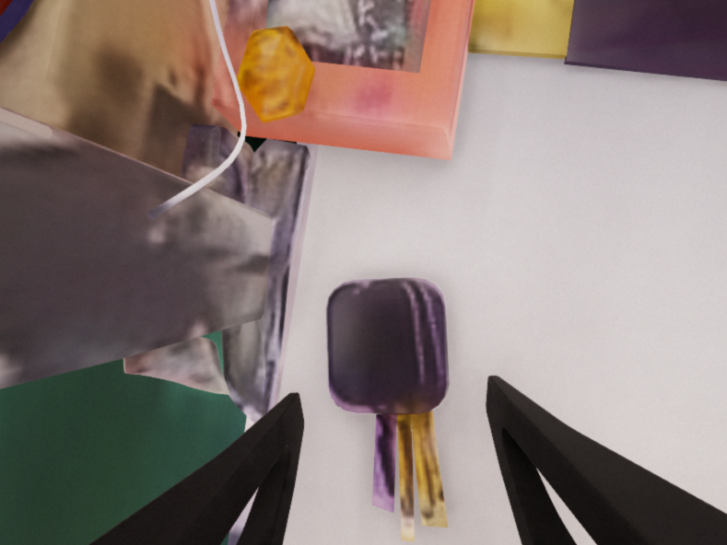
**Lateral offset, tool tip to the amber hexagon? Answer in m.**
To line the gripper up with the amber hexagon, it needs to move 0.034 m to the left.

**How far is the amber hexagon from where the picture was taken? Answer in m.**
The amber hexagon sits 0.105 m from the camera.

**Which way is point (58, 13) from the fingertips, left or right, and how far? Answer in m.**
To line the gripper up with point (58, 13), it needs to move 0.078 m to the left.

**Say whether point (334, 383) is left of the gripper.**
Yes

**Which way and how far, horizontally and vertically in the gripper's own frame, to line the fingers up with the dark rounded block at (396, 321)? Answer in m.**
In the tool frame, pointing the fingers straight at the dark rounded block at (396, 321) calls for a shift of 0.001 m to the right and 0.018 m up.

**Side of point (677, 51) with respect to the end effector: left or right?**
To line up with point (677, 51), the gripper must shift right.

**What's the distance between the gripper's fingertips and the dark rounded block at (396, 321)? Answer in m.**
Measured from the fingertips, the dark rounded block is 0.025 m away.

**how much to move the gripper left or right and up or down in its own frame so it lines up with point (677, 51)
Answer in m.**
To center point (677, 51) on the tool axis, the gripper moves 0.106 m to the right and 0.110 m up.

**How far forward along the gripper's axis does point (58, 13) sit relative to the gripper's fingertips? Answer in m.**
The forward distance from the fingertips along the gripper's pointing direction to point (58, 13) is 0.009 m.

